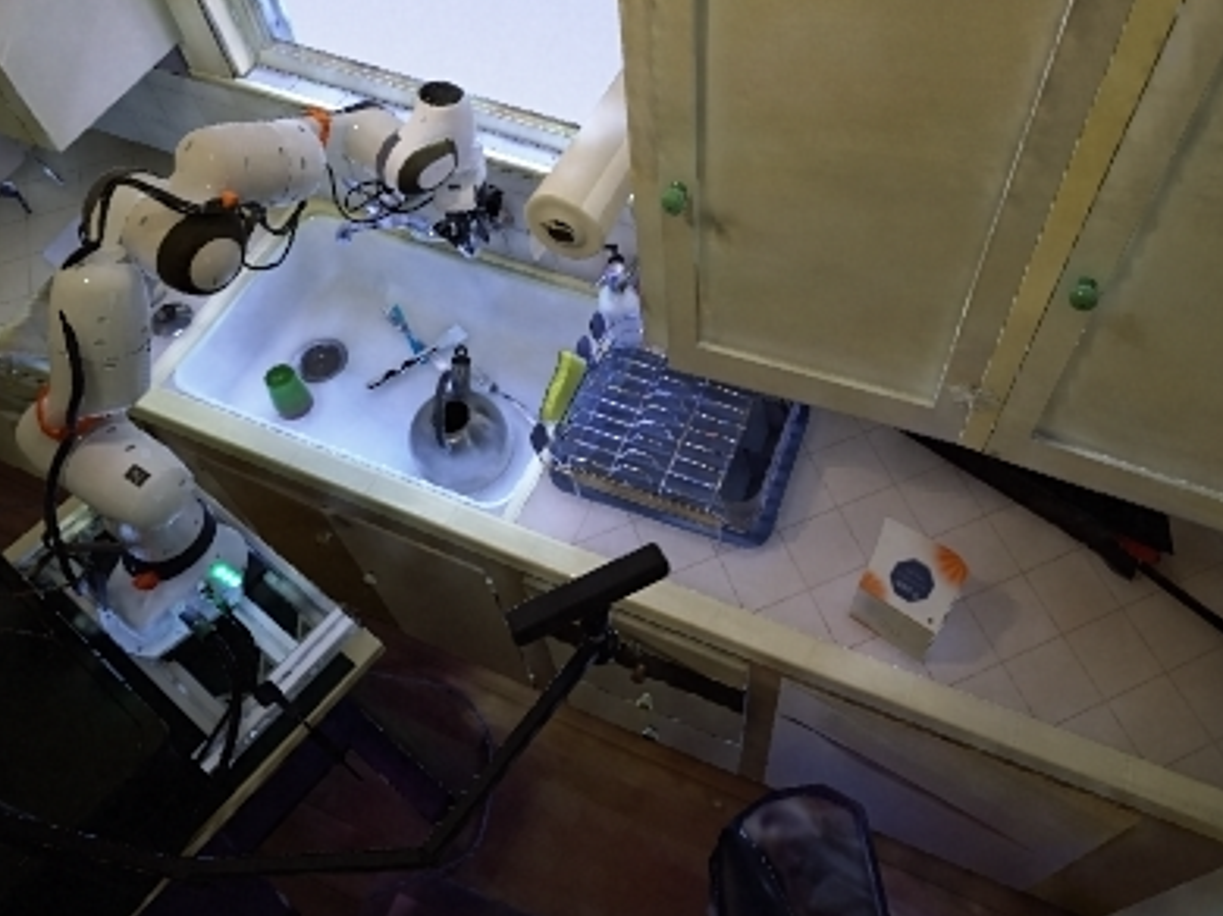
Checking the dish rack at [669, 431] against the white box at [910, 597], the one with less depth is the white box.
